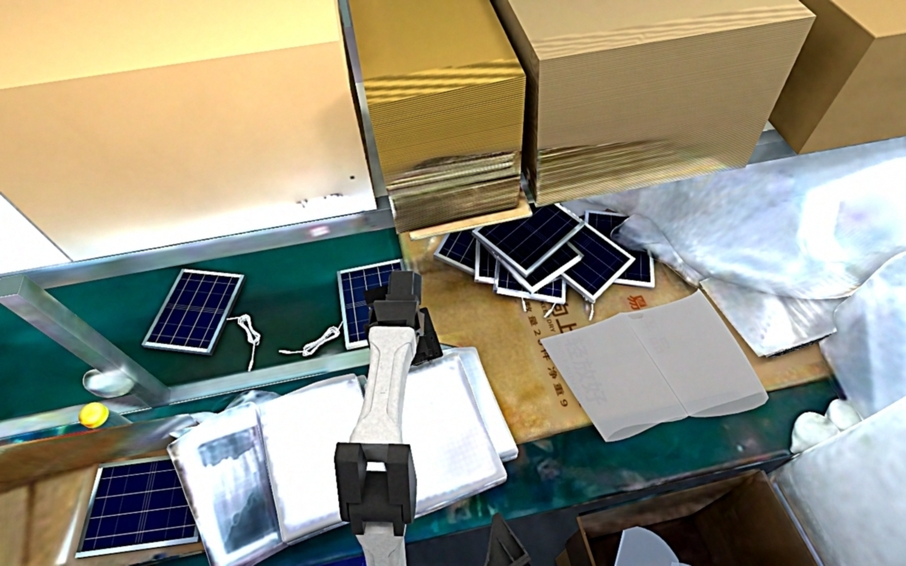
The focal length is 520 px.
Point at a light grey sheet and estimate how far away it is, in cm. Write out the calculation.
Pixel: (665, 351)
Edges: (574, 395), (738, 344)
Size in the image = √((738 − 574)² + (395 − 344)²) = 172 px
Actual size ≈ 38.1 cm
Depth = focal length × actual size ÷ size in the image = 520 × 38.1 ÷ 172 = 115.2 cm
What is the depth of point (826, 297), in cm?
113.3
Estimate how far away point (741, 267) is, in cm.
113.4
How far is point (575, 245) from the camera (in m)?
1.25
